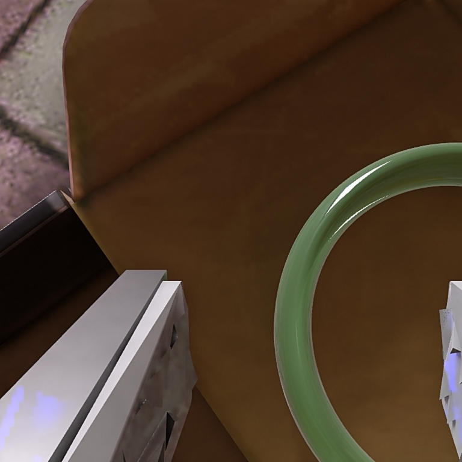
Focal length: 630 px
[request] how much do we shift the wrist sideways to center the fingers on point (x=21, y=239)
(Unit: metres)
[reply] Left 0.062 m.
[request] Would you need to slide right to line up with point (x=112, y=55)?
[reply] No.
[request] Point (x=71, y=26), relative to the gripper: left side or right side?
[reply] Left.
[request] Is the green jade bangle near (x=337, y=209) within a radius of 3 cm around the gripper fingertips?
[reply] No.
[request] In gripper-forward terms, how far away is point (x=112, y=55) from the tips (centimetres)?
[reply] Around 5.7 cm.
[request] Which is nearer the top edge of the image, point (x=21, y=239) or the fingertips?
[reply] Point (x=21, y=239).
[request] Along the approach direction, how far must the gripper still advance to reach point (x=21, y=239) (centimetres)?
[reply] Around 6.0 cm.
